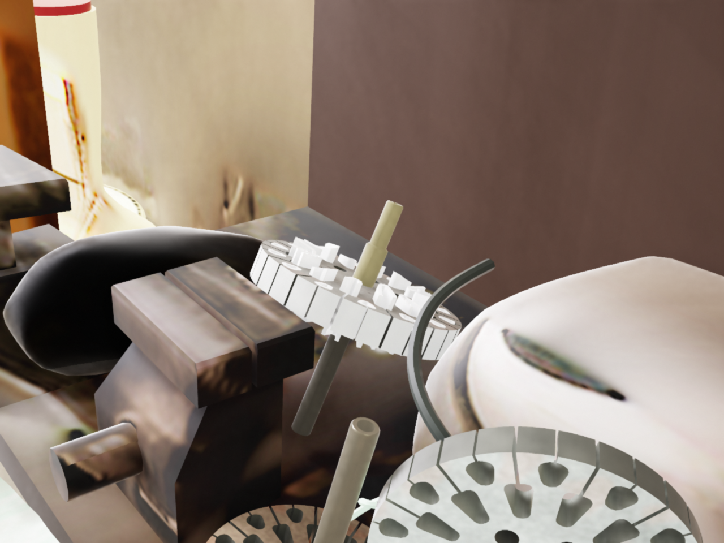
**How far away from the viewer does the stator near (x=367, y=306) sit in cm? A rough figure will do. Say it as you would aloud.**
forty-two centimetres

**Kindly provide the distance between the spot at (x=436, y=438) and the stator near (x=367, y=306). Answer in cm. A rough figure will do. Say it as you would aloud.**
ten centimetres

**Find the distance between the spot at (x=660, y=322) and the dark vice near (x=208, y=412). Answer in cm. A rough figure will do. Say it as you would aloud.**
twenty-two centimetres

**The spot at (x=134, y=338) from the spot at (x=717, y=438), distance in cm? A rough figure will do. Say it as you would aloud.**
twenty-eight centimetres

